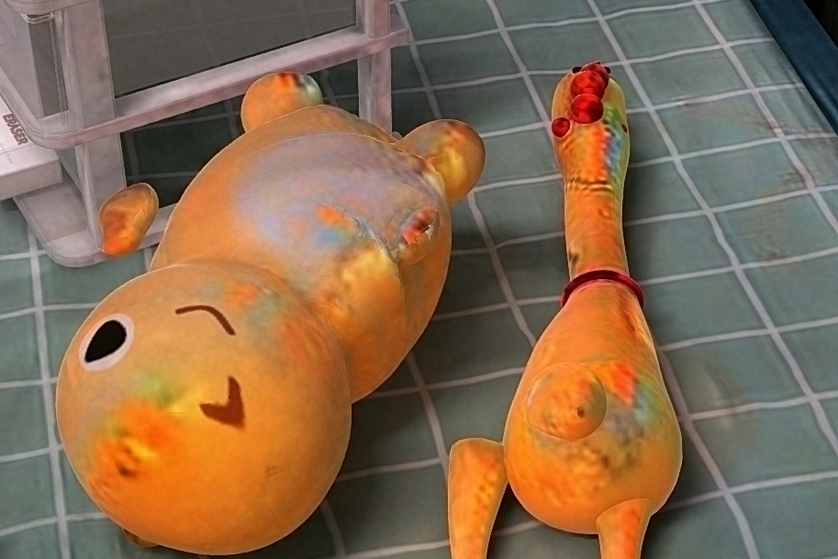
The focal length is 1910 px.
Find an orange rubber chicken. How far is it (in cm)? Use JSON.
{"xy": [607, 418], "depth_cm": 64.8}
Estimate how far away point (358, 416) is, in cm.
72.4
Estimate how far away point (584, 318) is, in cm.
69.4
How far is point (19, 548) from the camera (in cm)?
67.5
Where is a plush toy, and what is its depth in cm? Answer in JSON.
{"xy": [162, 415], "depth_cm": 60.8}
